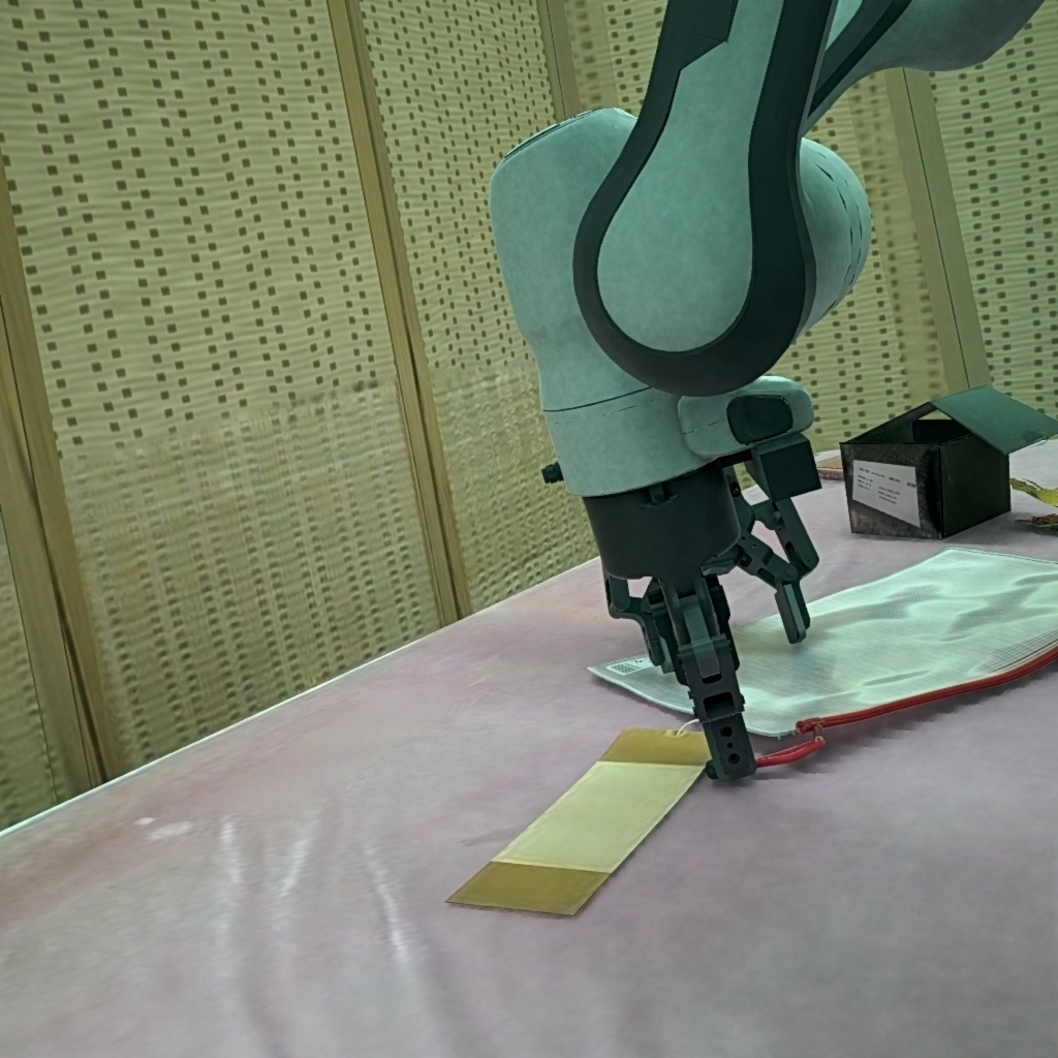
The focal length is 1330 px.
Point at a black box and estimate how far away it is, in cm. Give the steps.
Pixel: (897, 493)
Endpoints: (848, 508), (1055, 419)
Apparent size = sqrt((1055 - 848)**2 + (508 - 419)**2) = 225 px
Real size ~ 19.2 cm
Distance = focal length * real size / apparent size = 1330 * 19.2 / 225 = 113.5 cm
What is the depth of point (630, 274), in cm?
52.5
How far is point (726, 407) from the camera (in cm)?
65.1
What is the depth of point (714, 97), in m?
0.506
